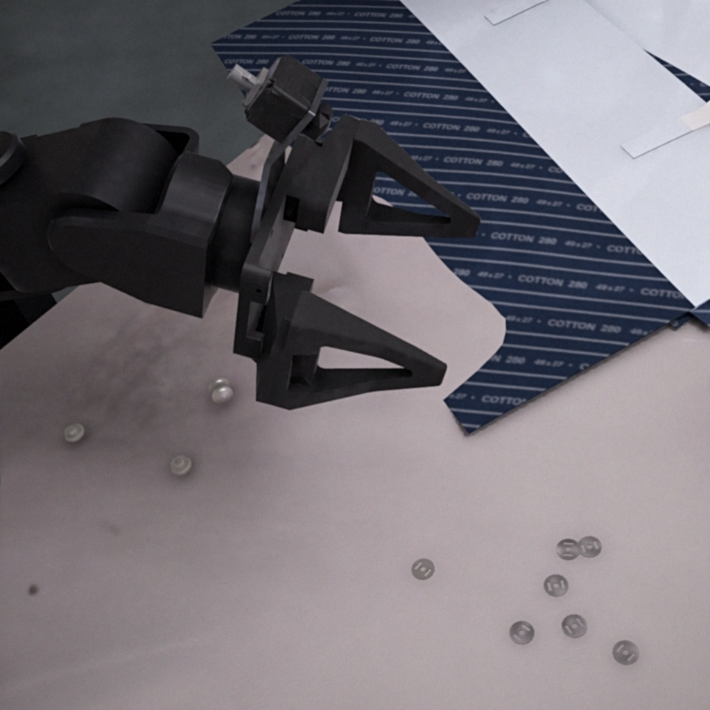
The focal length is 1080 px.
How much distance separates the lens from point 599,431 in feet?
1.996

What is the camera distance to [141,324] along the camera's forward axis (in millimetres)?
744

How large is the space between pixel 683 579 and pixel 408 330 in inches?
9.30

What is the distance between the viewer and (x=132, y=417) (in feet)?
2.260

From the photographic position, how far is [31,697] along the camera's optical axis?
573 millimetres

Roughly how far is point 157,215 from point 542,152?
354mm

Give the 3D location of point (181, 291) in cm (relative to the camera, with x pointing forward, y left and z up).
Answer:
(52.2, 8.4, 3.1)

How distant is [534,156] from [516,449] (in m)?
0.246

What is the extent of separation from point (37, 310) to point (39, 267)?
577 mm

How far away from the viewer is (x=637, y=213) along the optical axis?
701 millimetres

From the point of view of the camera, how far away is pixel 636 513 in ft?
1.870

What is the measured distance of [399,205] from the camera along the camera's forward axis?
30.25 inches

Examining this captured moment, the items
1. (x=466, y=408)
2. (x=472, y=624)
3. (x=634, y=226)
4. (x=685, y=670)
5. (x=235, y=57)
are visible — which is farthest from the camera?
(x=235, y=57)

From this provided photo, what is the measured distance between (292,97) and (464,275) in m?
0.283

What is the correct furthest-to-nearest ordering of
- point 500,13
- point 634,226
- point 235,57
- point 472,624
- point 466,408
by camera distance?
1. point 235,57
2. point 500,13
3. point 634,226
4. point 466,408
5. point 472,624

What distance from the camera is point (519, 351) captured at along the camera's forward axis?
2.155 ft

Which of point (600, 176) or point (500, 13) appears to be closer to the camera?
point (600, 176)

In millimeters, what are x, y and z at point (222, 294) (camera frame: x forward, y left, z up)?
(747, 92, 42)

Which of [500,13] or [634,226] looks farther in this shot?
[500,13]

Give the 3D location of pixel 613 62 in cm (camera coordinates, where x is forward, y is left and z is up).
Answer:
(80.6, -19.3, 21.9)

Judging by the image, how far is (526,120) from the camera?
2.580 ft

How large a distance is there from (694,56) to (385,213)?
347 millimetres
